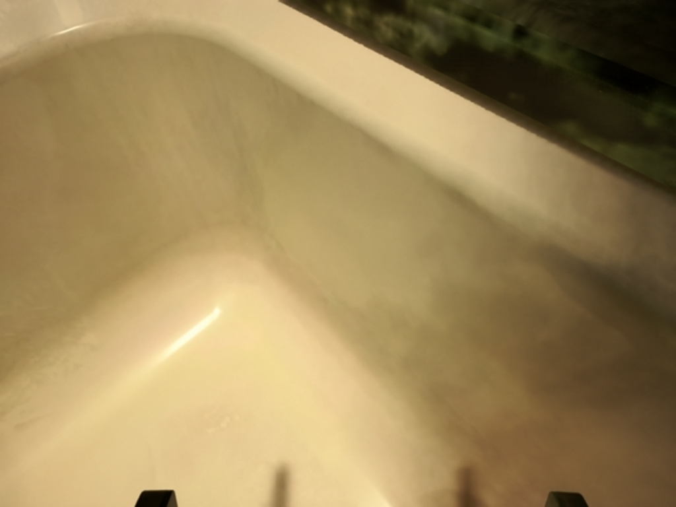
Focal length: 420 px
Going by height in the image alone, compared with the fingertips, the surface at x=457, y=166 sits higher.
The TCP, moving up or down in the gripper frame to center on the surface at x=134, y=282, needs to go 28 millimetres down.
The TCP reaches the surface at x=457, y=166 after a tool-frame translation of 29 millimetres to the right, 73 millimetres up and 40 millimetres forward.
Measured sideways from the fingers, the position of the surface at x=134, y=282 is 136 millimetres to the left.
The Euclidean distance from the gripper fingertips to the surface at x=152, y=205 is 201 millimetres.
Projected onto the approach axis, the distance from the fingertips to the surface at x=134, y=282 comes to 163 millimetres.
